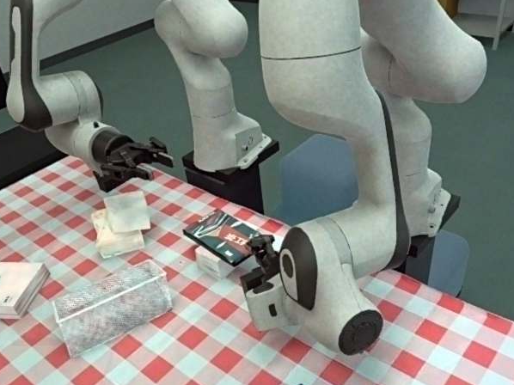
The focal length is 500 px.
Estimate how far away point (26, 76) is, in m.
0.905
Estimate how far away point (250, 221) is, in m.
1.109
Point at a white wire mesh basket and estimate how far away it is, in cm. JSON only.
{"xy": [87, 309], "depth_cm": 81.2}
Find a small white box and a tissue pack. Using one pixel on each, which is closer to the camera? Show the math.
Small white box: at (221, 270), depth ≈ 95.5 cm
Tissue pack: at (121, 219), depth ≈ 106.9 cm
Comparison: 95.5 < 106.9
Closer: small white box
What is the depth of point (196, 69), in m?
1.142
